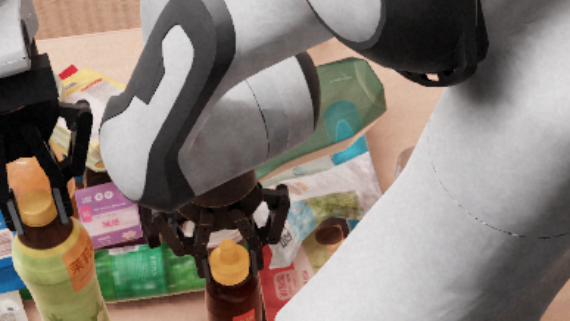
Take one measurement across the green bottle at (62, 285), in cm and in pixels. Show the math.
Real span: about 6.1 cm
Edge pixels: (31, 293), (97, 278)
Span in the image = sqrt((97 - 31)^2 + (293 - 278)^2) = 68 px
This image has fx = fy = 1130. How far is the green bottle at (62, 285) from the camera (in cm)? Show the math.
Depth = focal length * real span / span in the image = 1130 * 6.1 / 68 = 101.4 cm
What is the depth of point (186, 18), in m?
0.709
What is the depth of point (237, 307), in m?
1.170
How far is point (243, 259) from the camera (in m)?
1.148
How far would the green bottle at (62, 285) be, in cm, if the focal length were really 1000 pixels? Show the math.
Depth = focal length * real span / span in the image = 1000 * 6.1 / 68 = 89.7 cm
